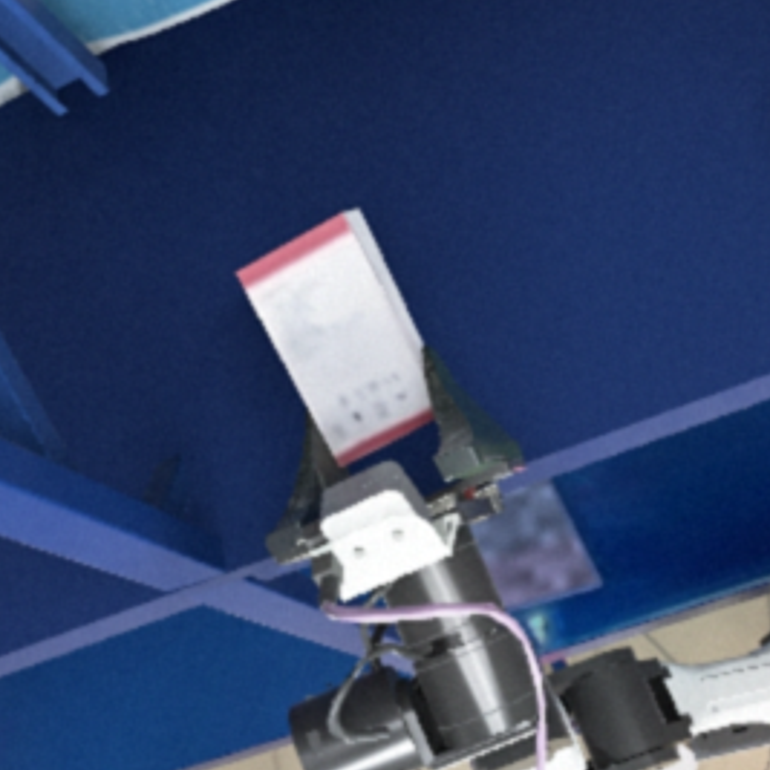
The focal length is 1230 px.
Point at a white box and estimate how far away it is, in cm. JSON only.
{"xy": [307, 284], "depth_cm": 67.4}
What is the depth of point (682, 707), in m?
0.94
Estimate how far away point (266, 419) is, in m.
0.80
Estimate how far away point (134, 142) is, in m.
0.90
